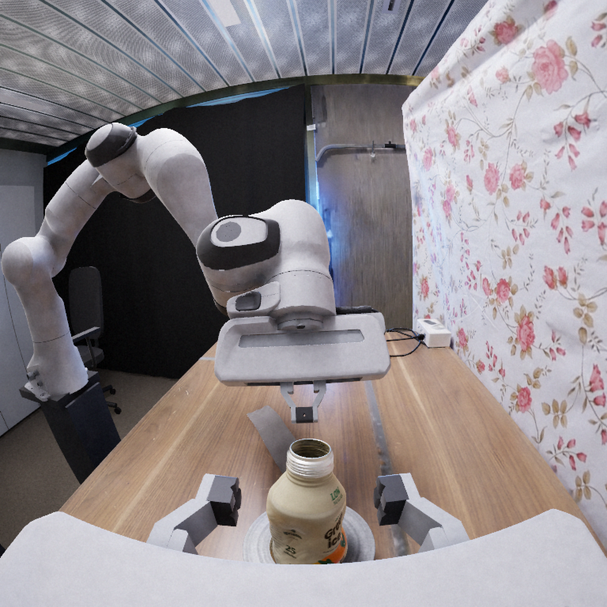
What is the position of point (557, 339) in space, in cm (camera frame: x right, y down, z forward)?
(39.4, 5.6, 33.7)

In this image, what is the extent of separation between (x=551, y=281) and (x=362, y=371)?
346mm

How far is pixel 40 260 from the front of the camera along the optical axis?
1.498ft

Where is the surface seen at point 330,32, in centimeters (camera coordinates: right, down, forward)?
(15.7, -155.6, 119.1)

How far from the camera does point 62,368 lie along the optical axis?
54.0cm

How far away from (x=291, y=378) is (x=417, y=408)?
343 millimetres

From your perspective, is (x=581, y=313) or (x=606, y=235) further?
(x=581, y=313)

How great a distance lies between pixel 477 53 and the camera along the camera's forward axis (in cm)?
39.5

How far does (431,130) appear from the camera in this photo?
0.735 meters

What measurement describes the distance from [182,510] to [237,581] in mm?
42

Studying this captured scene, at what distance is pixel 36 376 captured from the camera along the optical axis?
52.0 cm

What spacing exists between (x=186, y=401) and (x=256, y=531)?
0.402 meters

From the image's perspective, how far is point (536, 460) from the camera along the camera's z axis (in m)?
0.320

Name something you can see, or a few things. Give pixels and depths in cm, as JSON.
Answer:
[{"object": "white power adapter box", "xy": [439, 337], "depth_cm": 78.7}, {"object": "grey duct tape", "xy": [280, 445], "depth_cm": 44.3}, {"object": "bottle", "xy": [315, 527], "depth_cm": 18.3}]

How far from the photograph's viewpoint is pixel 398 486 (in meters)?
0.101

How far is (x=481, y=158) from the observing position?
0.507 metres

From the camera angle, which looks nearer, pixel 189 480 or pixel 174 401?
pixel 189 480

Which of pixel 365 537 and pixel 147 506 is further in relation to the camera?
pixel 147 506
